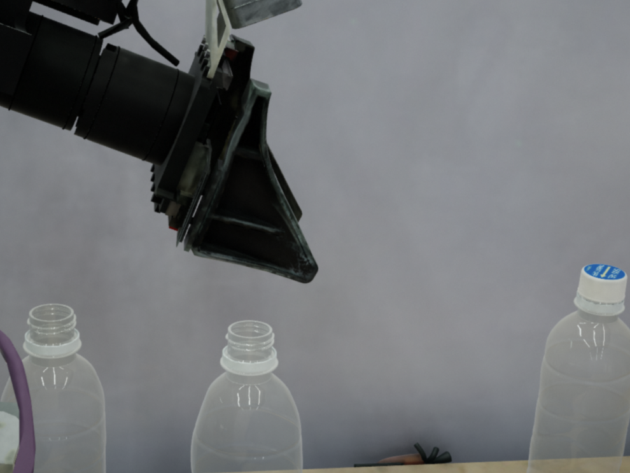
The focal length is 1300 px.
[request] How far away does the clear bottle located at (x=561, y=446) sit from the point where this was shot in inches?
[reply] 33.7in.
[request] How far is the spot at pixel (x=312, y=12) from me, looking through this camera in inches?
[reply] 35.8in.
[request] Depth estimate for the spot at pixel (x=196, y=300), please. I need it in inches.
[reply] 38.2in.
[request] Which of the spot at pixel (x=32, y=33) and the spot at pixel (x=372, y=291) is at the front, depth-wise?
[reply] The spot at pixel (x=32, y=33).
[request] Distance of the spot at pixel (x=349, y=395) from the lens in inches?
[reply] 40.2in.
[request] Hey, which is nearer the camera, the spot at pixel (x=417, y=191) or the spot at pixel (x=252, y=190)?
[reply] The spot at pixel (x=252, y=190).
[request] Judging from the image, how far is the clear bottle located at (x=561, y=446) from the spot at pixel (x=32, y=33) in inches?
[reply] 16.8in.
